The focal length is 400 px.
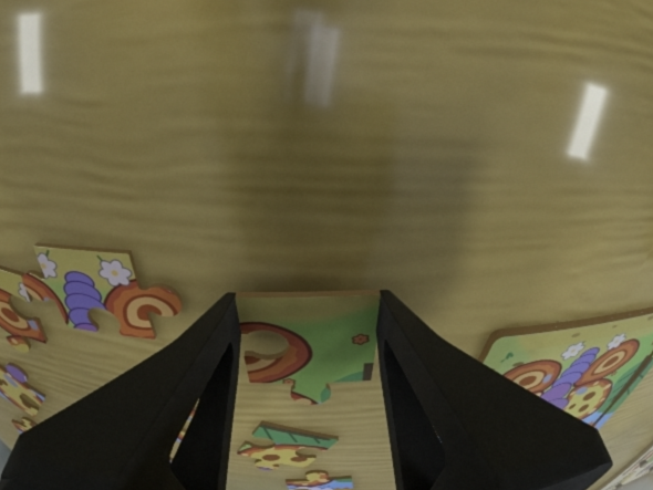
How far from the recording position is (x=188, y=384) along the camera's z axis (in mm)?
69

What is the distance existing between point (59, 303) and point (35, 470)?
11.9 cm

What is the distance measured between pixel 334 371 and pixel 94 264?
91 mm

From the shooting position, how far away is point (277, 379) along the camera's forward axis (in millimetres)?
133

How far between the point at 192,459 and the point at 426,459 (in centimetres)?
5.8

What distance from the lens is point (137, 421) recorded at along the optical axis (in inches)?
2.05

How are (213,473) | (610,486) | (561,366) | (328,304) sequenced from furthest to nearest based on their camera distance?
(610,486) > (561,366) > (328,304) > (213,473)

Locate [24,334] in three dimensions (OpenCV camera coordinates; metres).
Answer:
(-0.141, 0.049, 0.147)

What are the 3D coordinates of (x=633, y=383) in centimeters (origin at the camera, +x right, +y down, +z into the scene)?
(20.3, 10.3, 20.0)

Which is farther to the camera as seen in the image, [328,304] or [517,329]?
[517,329]

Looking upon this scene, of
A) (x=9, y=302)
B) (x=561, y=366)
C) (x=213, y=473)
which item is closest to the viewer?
(x=213, y=473)

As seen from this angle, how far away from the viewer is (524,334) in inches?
5.92

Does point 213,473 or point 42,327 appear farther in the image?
point 42,327

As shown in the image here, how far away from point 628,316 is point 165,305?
0.210 meters

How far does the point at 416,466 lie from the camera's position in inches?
3.47

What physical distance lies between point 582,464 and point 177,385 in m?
0.064

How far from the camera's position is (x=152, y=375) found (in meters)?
0.065

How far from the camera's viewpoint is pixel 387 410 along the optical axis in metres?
0.102

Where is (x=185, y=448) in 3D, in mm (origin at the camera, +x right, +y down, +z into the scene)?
(-35, 54, 89)

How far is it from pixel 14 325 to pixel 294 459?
0.163 m

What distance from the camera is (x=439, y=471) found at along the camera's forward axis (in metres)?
0.087

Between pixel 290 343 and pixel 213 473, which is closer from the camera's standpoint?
pixel 213 473

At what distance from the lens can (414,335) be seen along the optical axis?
0.083 m
